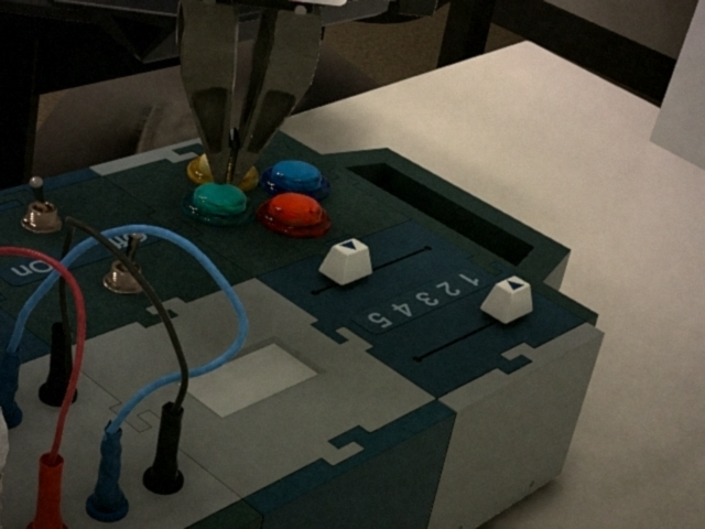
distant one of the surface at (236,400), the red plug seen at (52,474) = surface at (236,400)
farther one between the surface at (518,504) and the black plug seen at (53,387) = surface at (518,504)
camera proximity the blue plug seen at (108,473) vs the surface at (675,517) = blue plug seen at (108,473)
